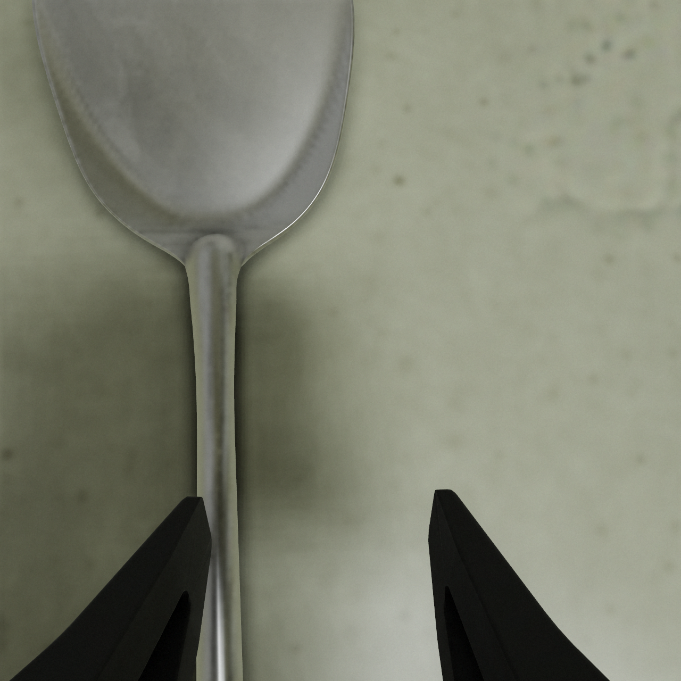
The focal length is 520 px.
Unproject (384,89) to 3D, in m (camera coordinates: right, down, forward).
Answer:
(0.016, -0.091, 0.188)

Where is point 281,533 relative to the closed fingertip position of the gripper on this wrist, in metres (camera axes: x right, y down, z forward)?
(-0.014, 0.028, 0.068)

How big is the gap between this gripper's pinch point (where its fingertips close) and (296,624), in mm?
85

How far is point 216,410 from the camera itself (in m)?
0.15

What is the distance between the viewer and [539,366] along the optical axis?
174 mm

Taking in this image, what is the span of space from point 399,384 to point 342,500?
41 mm

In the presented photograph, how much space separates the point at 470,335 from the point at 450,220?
4.1 cm

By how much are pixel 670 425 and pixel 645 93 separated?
0.394 feet

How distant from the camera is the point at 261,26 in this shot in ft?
0.54

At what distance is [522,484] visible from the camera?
16.8 centimetres

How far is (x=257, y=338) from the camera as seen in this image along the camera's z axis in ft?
0.57

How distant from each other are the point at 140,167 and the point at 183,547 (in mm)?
133

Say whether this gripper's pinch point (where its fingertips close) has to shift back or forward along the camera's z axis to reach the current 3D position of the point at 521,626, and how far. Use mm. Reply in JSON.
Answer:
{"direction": "back", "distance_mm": 37}

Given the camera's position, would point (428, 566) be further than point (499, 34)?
No

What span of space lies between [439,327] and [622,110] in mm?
107

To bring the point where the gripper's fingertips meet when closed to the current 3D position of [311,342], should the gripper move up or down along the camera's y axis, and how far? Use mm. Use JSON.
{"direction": "up", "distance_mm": 32}

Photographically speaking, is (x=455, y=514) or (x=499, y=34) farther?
(x=499, y=34)

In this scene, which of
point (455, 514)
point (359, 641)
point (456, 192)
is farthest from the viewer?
point (456, 192)

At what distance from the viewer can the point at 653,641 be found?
0.16 meters

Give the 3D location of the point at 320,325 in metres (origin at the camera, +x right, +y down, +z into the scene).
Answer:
(-0.007, -0.005, 0.174)

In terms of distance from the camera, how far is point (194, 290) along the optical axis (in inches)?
6.39

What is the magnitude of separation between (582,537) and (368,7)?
0.655 ft

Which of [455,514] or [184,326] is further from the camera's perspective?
[184,326]

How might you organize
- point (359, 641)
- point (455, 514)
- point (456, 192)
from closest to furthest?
point (455, 514)
point (359, 641)
point (456, 192)

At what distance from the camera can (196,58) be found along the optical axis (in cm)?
16.5

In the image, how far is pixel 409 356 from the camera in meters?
0.17

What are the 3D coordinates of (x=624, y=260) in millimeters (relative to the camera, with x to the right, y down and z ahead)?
(99, -28, 181)
